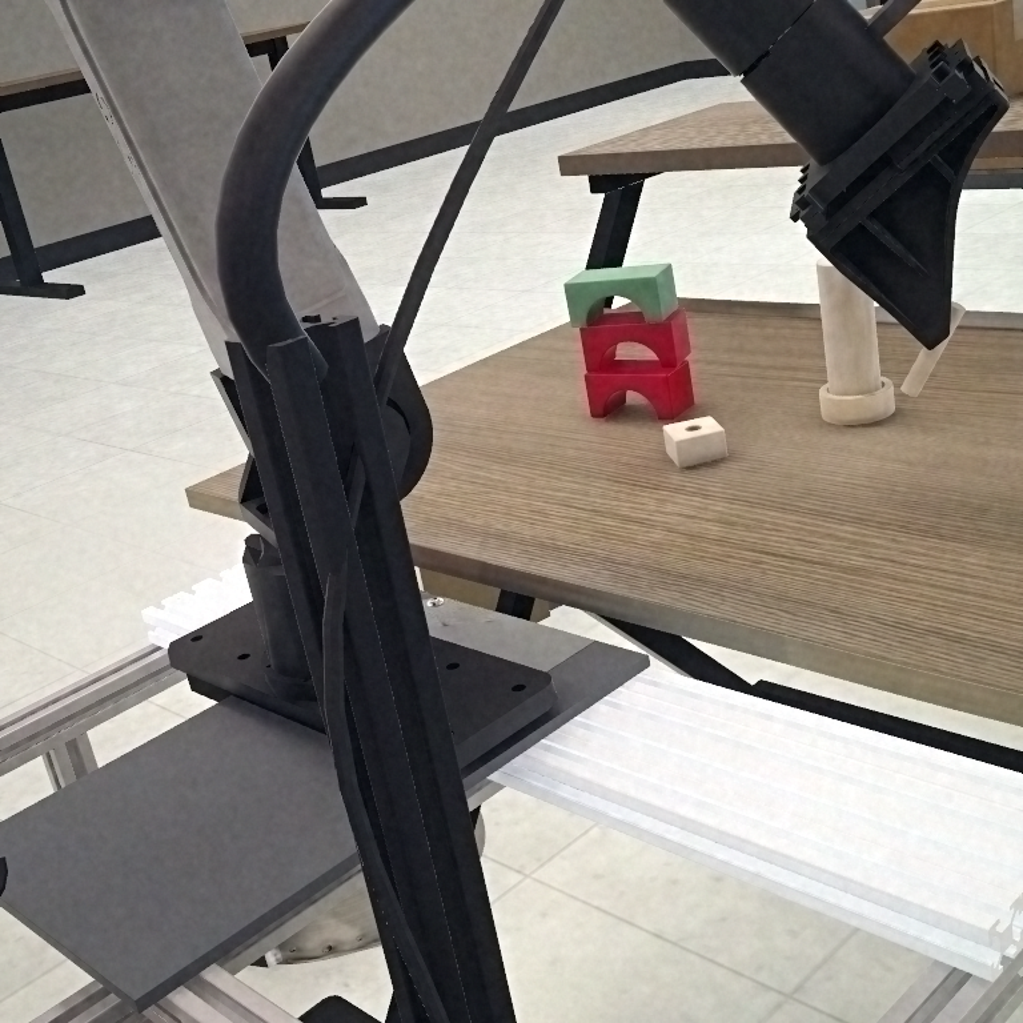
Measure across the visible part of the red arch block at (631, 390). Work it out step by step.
Actual size ≈ 6.7 cm
Opposite edges: (586, 390), (692, 390)
Apparent size = 692 - 586 = 106 px
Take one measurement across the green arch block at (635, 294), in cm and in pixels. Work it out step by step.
Actual size ≈ 6.7 cm
Opposite edges: (566, 300), (675, 291)
Apparent size = √((675 - 566)² + (300 - 291)²) = 109 px
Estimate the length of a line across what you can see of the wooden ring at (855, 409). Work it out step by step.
Actual size ≈ 4.1 cm
Opposite edges: (820, 405), (893, 398)
Apparent size = √((893 - 820)² + (405 - 398)²) = 73 px
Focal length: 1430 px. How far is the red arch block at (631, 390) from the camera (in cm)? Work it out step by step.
Depth = focal length × actual size / apparent size = 1430 × 6.7 / 106 = 90.4 cm
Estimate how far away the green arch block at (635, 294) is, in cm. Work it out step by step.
Depth = focal length × actual size / apparent size = 1430 × 6.7 / 109 = 87.9 cm
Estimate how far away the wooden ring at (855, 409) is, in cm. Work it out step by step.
Depth = focal length × actual size / apparent size = 1430 × 4.1 / 73 = 80.3 cm
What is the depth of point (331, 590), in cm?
28.9
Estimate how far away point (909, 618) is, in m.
0.590
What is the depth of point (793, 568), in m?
0.655
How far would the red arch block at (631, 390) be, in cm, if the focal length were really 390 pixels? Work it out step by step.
Depth = focal length × actual size / apparent size = 390 × 6.7 / 106 = 24.7 cm
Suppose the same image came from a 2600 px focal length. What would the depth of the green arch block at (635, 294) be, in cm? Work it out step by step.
Depth = focal length × actual size / apparent size = 2600 × 6.7 / 109 = 159.8 cm
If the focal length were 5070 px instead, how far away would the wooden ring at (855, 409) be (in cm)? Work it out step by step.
Depth = focal length × actual size / apparent size = 5070 × 4.1 / 73 = 284.8 cm
